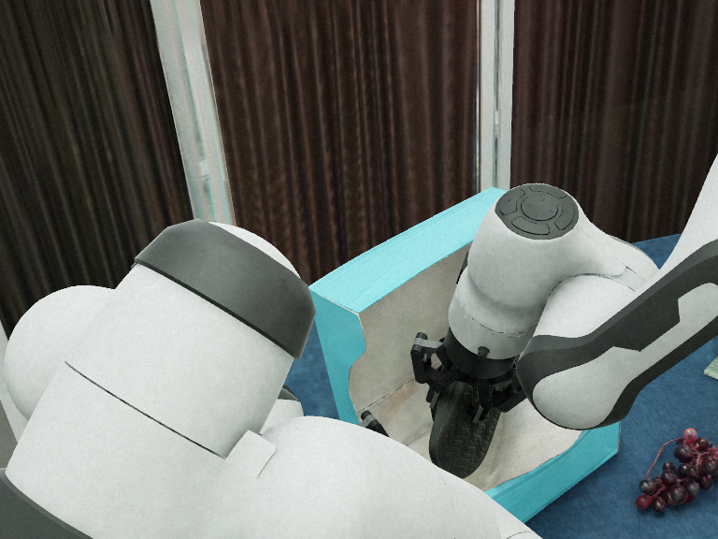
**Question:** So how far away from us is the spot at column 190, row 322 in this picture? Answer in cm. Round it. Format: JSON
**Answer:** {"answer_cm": 52}

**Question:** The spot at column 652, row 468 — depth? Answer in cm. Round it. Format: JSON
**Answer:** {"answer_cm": 127}

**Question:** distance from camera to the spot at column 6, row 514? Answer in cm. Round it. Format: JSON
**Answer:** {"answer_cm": 51}

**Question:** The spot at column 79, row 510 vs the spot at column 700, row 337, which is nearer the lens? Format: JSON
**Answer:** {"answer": "spot at column 79, row 510"}

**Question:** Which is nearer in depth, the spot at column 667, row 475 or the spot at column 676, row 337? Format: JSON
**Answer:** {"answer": "spot at column 676, row 337"}

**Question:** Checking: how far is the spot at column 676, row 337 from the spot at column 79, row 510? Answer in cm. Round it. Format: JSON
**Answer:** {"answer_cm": 47}

